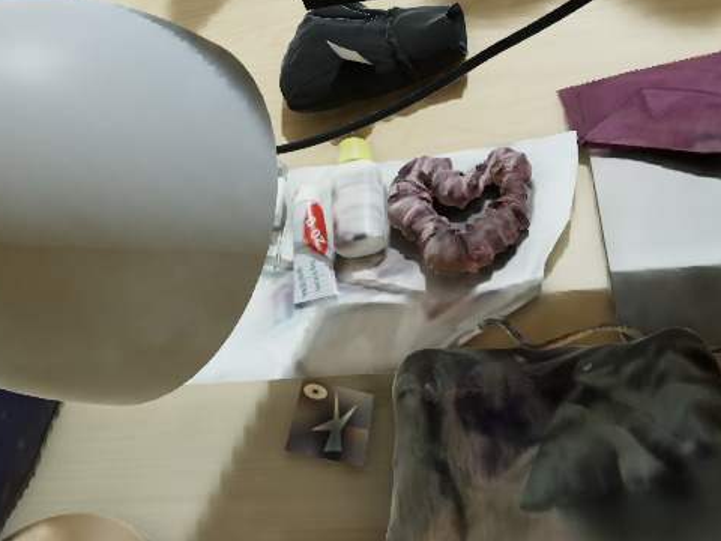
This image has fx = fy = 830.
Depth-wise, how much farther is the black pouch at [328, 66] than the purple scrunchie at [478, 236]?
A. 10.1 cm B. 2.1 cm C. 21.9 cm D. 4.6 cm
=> A.
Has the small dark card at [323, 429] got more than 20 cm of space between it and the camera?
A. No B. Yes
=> B.
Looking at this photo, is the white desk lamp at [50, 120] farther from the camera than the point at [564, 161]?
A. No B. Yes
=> A.
